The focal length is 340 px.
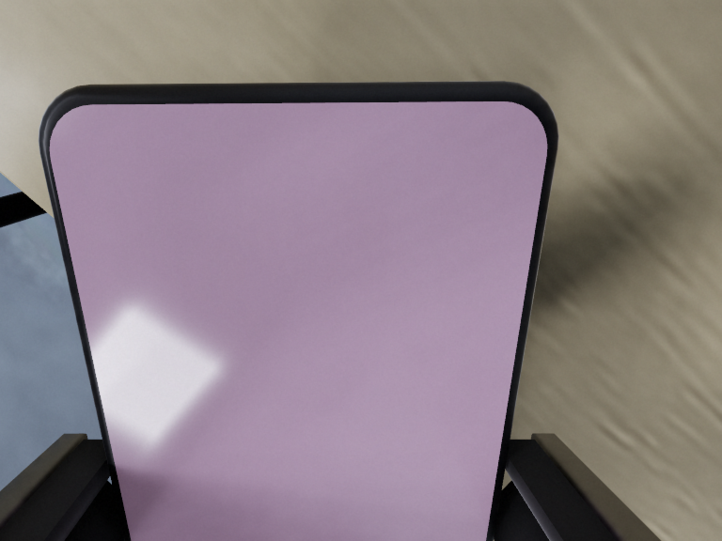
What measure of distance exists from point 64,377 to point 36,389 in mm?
127

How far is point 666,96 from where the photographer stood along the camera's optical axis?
0.099 m

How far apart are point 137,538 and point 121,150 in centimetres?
7.1

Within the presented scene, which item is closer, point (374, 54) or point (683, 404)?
point (374, 54)

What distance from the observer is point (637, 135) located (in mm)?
101

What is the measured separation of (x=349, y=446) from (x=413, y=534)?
0.080ft

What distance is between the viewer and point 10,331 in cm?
93.6

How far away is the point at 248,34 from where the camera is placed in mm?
93

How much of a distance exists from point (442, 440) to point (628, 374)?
92 millimetres

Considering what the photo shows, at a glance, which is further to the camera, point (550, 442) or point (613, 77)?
point (613, 77)

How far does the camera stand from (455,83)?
47mm

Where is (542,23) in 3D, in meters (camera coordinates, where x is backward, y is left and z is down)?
(-0.094, -0.046, -0.064)

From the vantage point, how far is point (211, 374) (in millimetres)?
54

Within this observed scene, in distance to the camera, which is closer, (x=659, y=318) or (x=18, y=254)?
(x=659, y=318)

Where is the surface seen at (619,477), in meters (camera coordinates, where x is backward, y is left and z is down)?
(-0.131, -0.089, 0.073)

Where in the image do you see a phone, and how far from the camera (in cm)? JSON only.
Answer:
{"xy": [272, 291], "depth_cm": 5.1}

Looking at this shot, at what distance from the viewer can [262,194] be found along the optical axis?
4.7 centimetres

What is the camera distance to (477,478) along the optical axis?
0.065 meters
